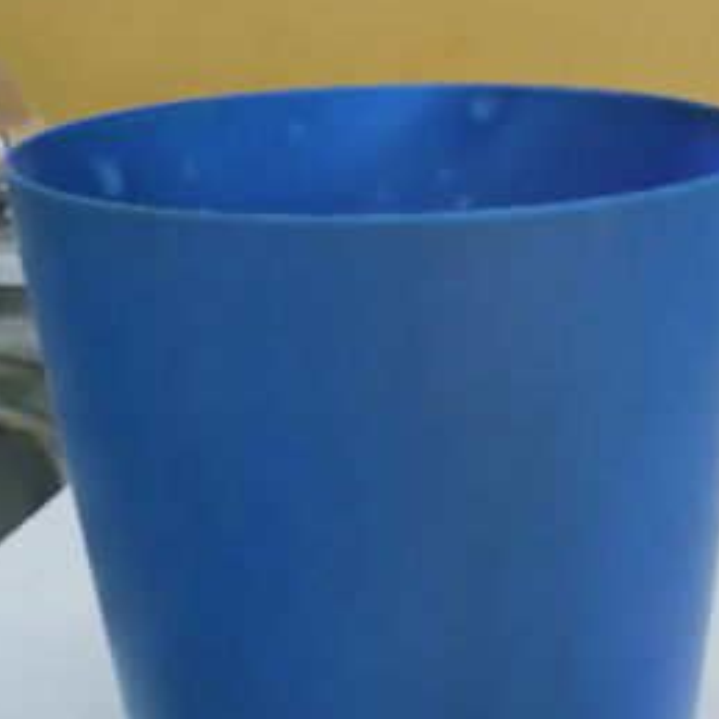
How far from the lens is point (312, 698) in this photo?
0.15 metres

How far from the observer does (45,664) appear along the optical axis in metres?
0.35

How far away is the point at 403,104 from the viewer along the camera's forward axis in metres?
0.21

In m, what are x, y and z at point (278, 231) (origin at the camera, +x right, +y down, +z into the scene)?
(-0.007, -0.011, 0.128)

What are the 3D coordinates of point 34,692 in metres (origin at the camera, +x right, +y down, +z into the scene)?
(-0.074, 0.076, 0.338)

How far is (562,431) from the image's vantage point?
137 mm

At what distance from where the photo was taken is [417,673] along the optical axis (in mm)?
144

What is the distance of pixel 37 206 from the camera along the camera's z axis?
144mm

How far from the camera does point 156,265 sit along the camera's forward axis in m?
0.13

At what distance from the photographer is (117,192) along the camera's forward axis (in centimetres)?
19.0

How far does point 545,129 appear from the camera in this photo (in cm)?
20.2

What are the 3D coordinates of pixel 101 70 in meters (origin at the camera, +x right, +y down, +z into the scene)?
(-0.128, -0.145, 0.739)
